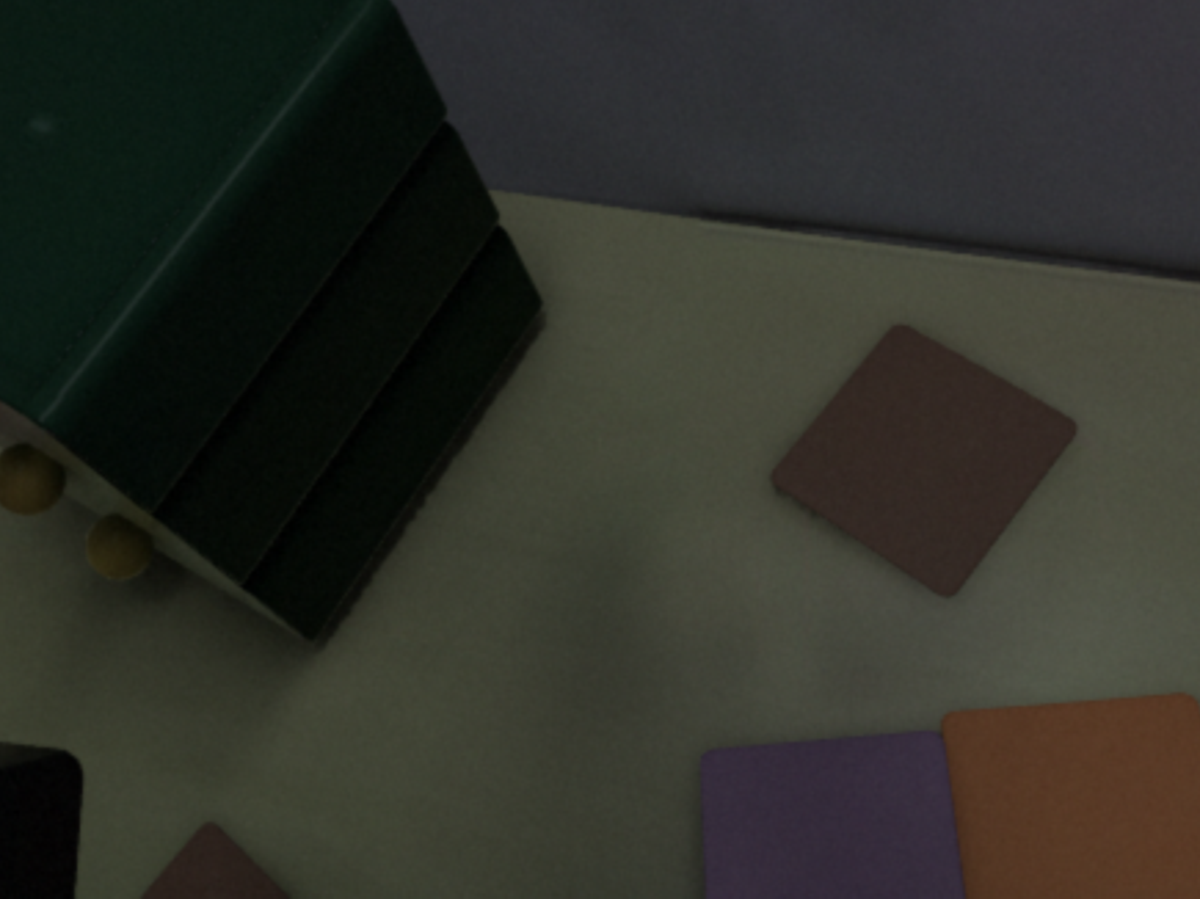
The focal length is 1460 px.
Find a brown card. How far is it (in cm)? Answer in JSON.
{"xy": [886, 434], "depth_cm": 64.6}
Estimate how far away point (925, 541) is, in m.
0.620
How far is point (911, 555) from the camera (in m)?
0.619
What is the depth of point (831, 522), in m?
0.632
